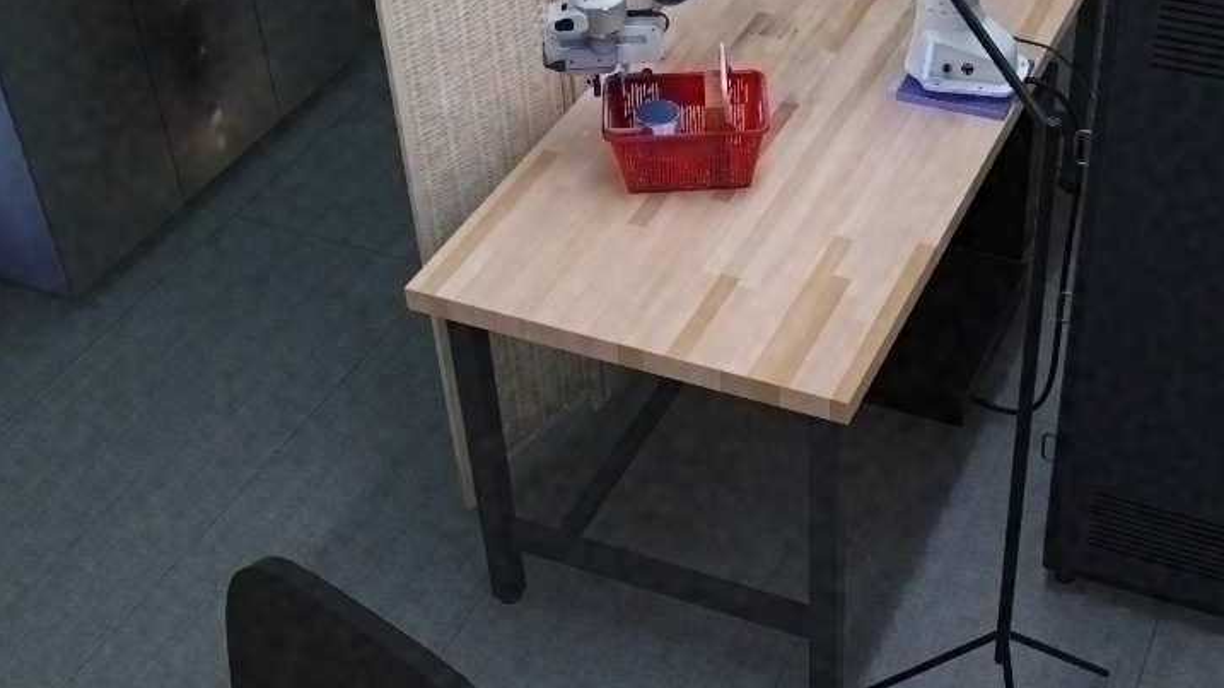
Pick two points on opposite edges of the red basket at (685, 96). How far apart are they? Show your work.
Actual size ≈ 28.1 cm
Edges: (602, 122), (769, 113)
Size in pixels = sqrt((769 - 602)^2 + (122 - 113)^2) = 167 px
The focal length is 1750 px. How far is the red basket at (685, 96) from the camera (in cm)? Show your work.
Depth = focal length * actual size / size in pixels = 1750 * 28.1 / 167 = 294.5 cm
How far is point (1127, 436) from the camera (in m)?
3.008
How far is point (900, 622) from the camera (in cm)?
325.5
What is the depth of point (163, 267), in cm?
416.5
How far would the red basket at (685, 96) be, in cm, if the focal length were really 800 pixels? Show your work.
Depth = focal length * actual size / size in pixels = 800 * 28.1 / 167 = 134.6 cm
